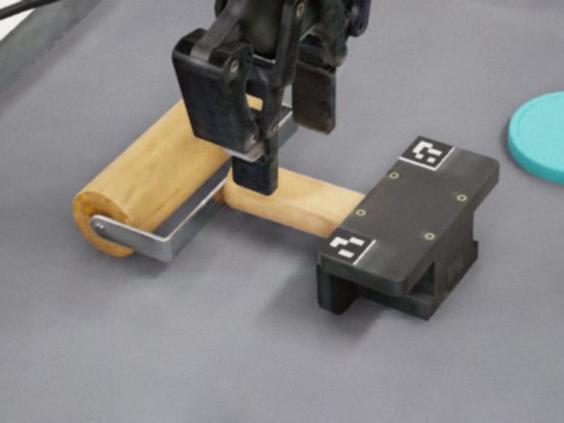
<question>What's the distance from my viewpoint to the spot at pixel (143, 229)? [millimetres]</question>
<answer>848 millimeters.</answer>
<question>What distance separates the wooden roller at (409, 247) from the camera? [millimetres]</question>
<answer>794 millimeters.</answer>
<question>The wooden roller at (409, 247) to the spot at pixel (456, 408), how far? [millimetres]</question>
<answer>77 millimeters.</answer>
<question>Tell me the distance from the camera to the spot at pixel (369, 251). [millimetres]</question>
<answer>793 millimeters.</answer>
